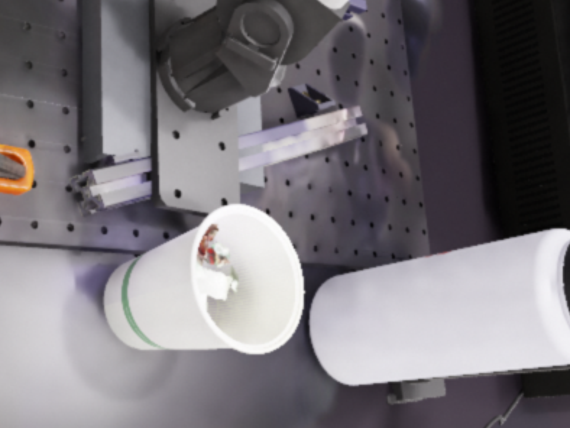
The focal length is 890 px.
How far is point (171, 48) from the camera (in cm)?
58.4
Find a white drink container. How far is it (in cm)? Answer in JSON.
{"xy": [486, 301], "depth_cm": 59.1}
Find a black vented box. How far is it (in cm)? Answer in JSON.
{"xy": [547, 103], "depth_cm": 90.4}
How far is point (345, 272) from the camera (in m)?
0.76
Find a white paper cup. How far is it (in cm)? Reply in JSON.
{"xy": [245, 321], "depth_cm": 57.5}
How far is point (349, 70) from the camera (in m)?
0.79
